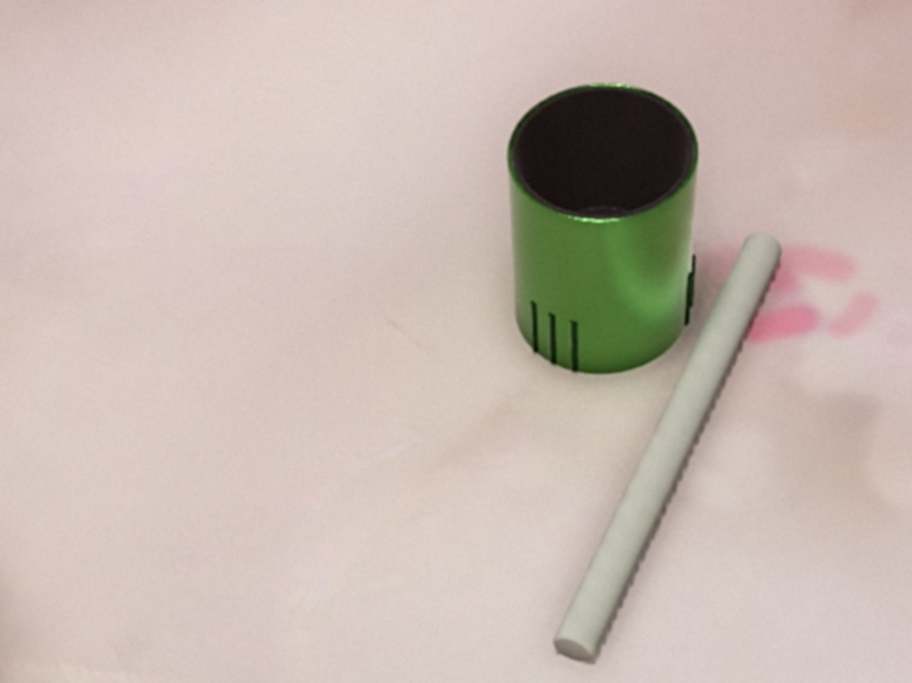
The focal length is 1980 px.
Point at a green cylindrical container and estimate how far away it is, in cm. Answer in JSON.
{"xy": [615, 305], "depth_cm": 37.8}
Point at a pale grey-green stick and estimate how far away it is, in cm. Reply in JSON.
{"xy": [656, 483], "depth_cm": 37.2}
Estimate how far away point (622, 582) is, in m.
0.364
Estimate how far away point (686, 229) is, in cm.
37.3
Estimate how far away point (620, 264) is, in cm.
36.8
